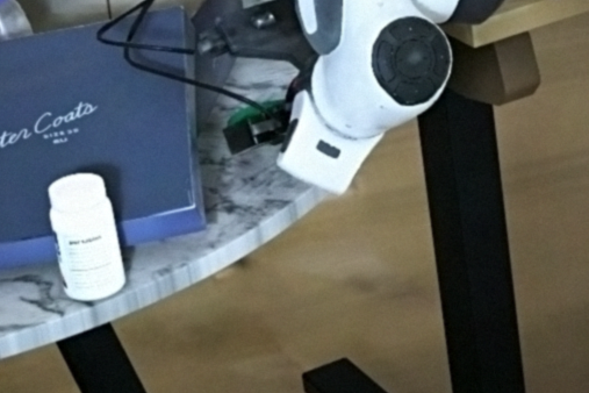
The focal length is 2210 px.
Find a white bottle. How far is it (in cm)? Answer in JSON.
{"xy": [81, 248], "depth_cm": 182.7}
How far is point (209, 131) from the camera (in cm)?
214.0
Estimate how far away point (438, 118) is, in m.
2.535
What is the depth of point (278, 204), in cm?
196.7
